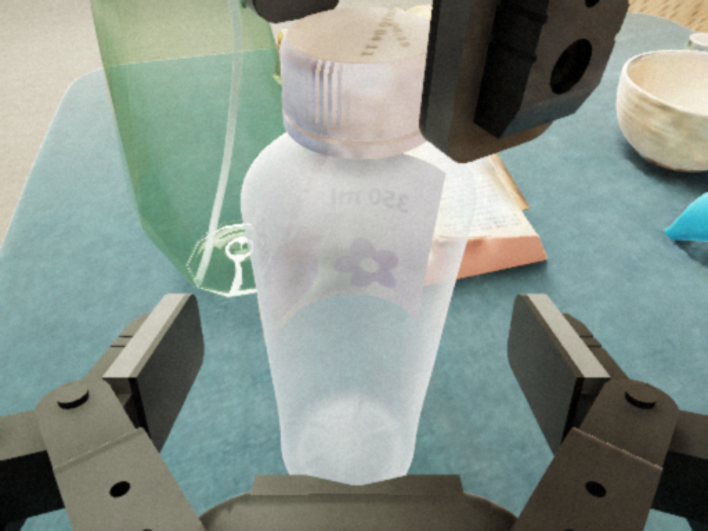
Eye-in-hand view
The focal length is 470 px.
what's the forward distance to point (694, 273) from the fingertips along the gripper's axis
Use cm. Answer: That'd be 13.7 centimeters.
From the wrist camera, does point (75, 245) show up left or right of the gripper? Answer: I'd say left.
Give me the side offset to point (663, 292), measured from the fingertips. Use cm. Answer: 17.7 centimeters to the right, approximately.
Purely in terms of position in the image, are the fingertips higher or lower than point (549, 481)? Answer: The fingertips are higher in the image.
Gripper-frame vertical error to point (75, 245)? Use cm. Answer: It's 4.8 centimeters down.
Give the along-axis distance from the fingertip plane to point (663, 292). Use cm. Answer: I'd say 12.3 centimeters.
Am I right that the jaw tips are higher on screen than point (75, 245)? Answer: No.
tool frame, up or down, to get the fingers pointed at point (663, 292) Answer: The gripper should go down.
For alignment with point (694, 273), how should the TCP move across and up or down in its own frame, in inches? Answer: You'd move 8.0 inches to the right and 2.1 inches down.
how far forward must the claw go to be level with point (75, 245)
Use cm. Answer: Approx. 16.7 centimeters.
